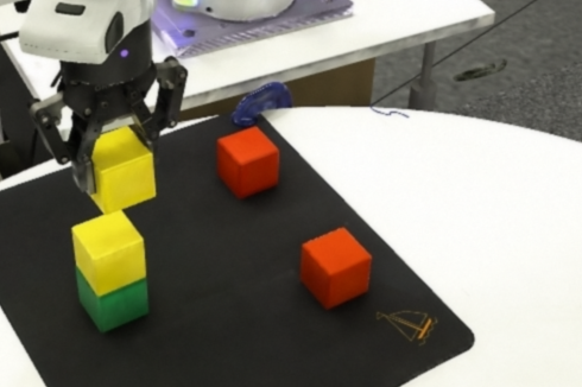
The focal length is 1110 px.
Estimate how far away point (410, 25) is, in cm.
145.0
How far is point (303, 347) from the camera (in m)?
1.039
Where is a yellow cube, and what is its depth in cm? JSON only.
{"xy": [127, 163], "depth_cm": 94.5}
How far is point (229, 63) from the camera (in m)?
1.356
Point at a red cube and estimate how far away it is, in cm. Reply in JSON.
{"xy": [253, 165], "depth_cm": 117.6}
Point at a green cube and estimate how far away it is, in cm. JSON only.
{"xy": [121, 308], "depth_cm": 103.4}
